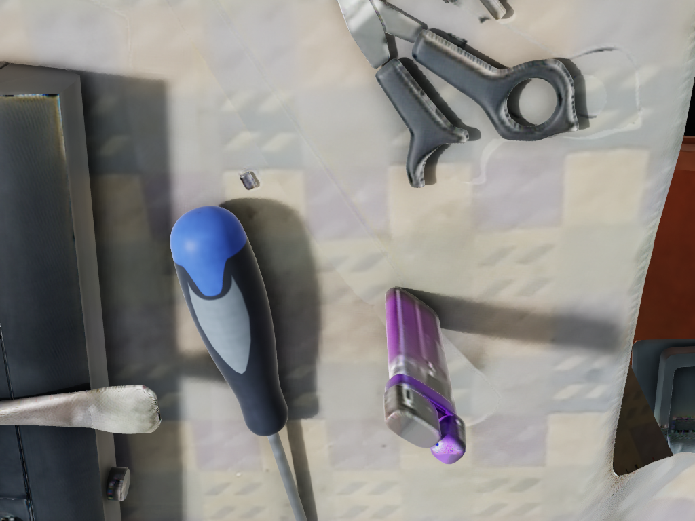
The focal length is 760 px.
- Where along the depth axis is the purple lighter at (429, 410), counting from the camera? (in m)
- 0.220 meters
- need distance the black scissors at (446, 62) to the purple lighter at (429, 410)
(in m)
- 0.105 meters
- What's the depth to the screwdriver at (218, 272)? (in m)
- 0.246 meters
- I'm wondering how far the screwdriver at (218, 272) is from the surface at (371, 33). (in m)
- 0.089 meters
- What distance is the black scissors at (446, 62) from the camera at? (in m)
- 0.234 meters
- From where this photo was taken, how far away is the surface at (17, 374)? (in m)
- 0.257 meters
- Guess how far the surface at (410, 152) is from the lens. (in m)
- 0.249 meters
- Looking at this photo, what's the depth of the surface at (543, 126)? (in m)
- 0.244 meters
